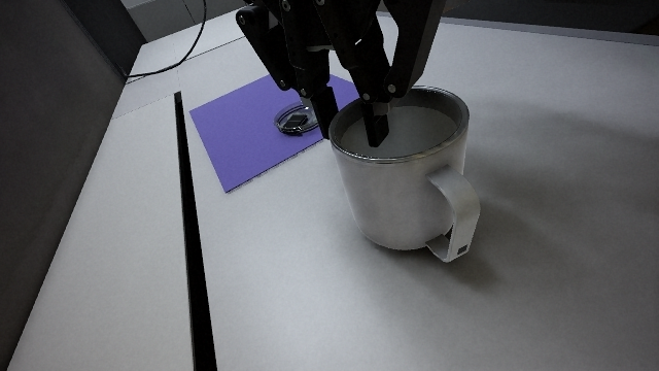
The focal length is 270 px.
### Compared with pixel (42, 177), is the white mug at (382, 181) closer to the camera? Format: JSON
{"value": true}

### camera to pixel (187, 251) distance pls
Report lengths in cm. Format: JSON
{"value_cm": 27.9}

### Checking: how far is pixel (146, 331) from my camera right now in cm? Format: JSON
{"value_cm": 21.5}

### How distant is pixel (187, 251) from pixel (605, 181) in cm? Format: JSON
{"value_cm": 37.6}

